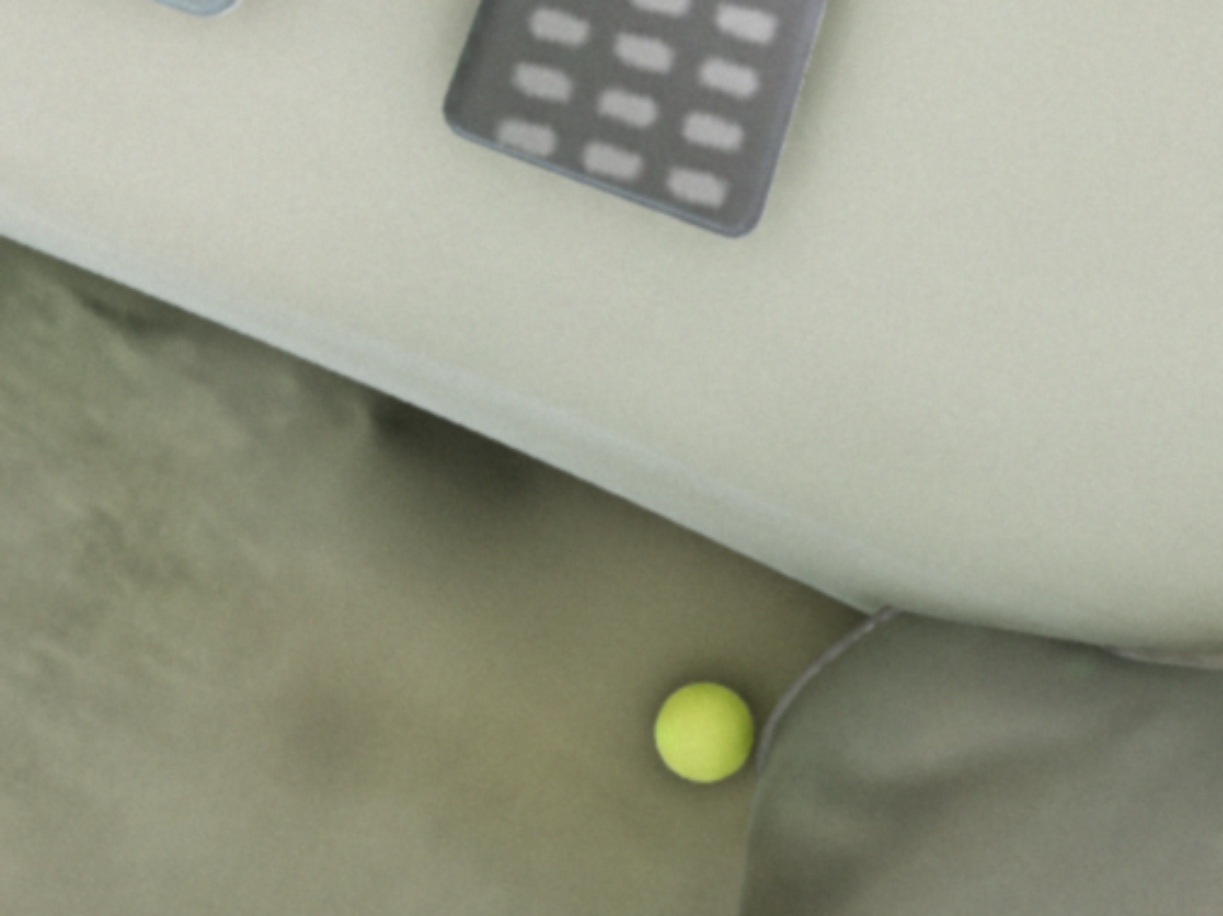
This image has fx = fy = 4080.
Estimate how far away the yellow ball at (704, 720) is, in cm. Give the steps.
Physical span: about 3.0 cm
Edges: (704, 683), (704, 779)
Span in pixels = 779 - 683 = 96 px
Distance from the camera = focal length * physical span / span in pixels = 4080 * 3.0 / 96 = 127.5 cm
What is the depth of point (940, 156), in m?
1.02
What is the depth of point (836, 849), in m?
1.16
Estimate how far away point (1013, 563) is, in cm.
109.9
